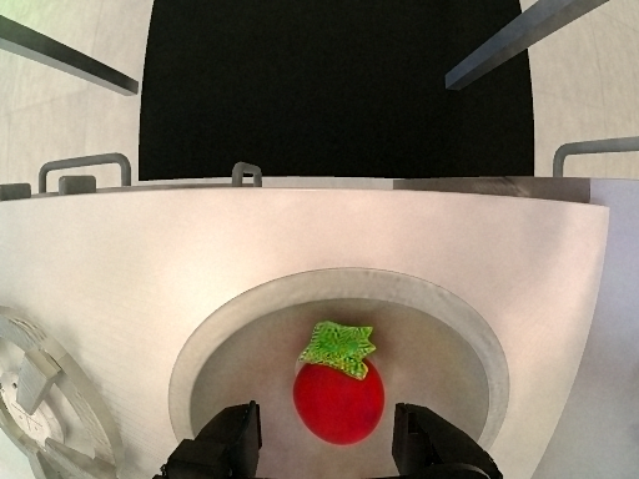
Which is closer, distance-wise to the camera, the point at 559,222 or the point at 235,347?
the point at 559,222

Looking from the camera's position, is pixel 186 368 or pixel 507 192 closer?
pixel 186 368

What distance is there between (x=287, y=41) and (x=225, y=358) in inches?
23.47

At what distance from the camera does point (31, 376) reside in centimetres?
10.1

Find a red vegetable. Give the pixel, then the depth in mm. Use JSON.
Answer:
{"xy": [331, 404], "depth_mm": 139}

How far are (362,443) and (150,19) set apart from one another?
2.645 ft

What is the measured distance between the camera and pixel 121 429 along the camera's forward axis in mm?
133

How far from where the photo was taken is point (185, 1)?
0.534 meters

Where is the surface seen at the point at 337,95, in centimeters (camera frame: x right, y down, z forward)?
(3.4, -26.7, 57.3)

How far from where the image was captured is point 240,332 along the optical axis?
0.472 feet

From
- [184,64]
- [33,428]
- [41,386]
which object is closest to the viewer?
[41,386]

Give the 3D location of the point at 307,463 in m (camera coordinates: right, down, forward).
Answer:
(-0.007, 0.138, 0.172)

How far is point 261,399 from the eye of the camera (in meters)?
0.178

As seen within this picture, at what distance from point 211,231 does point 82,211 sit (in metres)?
0.061

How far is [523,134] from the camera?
0.580 meters

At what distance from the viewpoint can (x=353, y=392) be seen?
14.0 centimetres

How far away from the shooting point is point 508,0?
52.6 cm

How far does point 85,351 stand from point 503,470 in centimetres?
23.4
